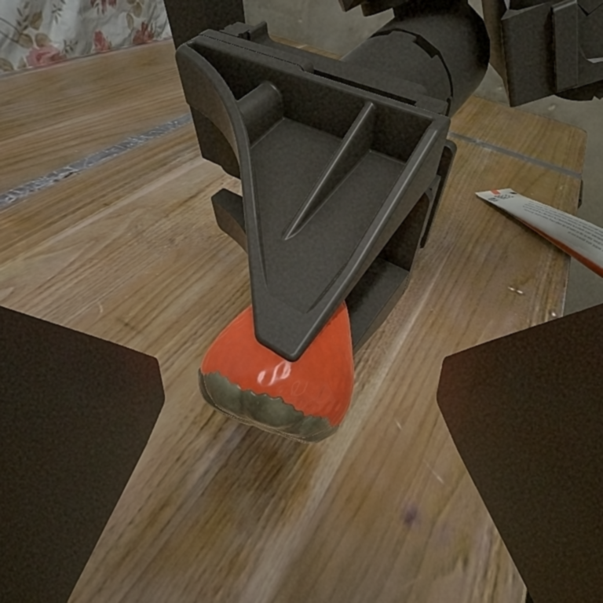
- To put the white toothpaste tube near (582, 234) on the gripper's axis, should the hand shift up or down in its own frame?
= down
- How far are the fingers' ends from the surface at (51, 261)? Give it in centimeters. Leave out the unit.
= 31
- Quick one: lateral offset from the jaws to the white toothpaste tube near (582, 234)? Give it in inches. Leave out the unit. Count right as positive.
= 11
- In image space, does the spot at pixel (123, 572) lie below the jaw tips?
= Yes
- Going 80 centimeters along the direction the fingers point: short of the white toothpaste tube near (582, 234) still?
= No
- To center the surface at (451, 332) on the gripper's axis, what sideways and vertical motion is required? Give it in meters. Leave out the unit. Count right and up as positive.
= (0.12, -0.12)
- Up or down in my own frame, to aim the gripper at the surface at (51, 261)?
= down
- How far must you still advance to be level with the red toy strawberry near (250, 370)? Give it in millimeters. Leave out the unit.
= 8
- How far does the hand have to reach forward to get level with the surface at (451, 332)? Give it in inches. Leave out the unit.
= 8
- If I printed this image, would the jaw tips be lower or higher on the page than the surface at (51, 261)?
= Lower
